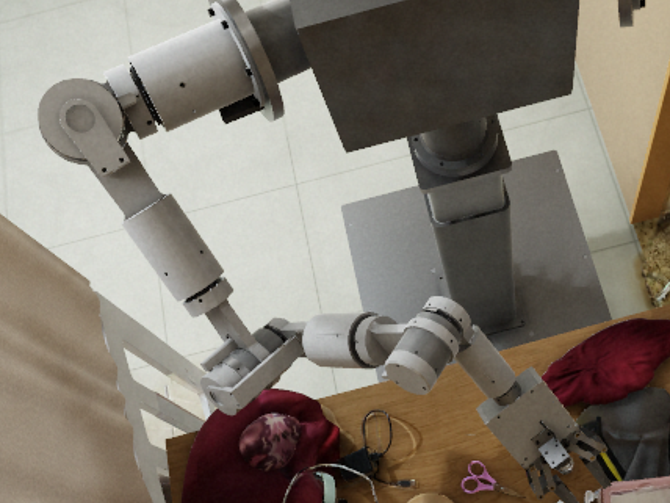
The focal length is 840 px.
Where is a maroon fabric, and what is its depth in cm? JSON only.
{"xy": [608, 381], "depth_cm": 128.9}
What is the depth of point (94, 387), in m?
1.298
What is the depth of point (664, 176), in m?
2.232
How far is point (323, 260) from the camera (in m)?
2.542
